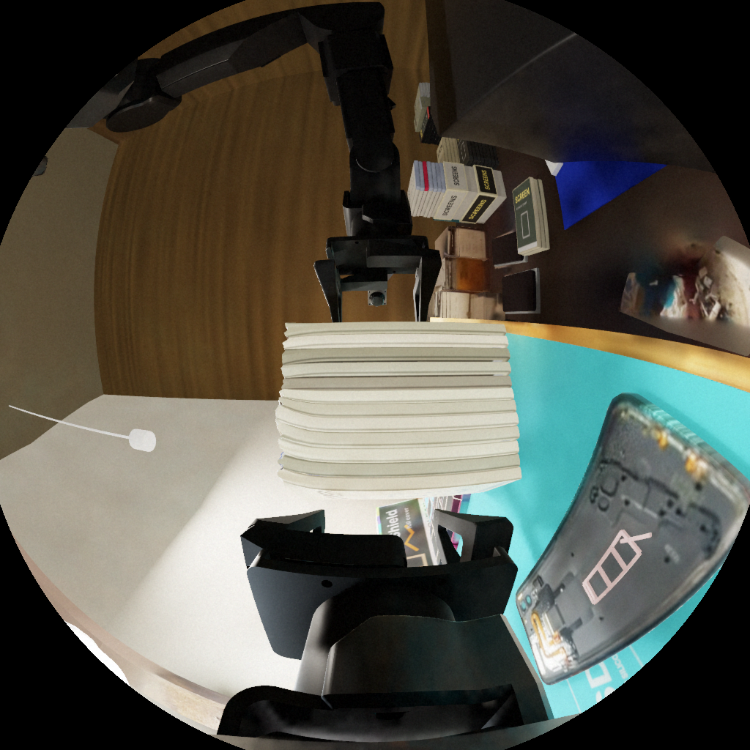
Q: I'm aiming for the spot at column 359, row 242: left or right from here?
A: left
Q: Vertical offset of the spot at column 381, row 176 w.r.t. gripper axis, tool frame. Measure in m. Use signs: + is up.
A: 0.328
Q: How much up-down offset separates the spot at column 359, row 242 from the TCP's approach line in the tool frame? Measure in m. Positive means up.
A: 0.233
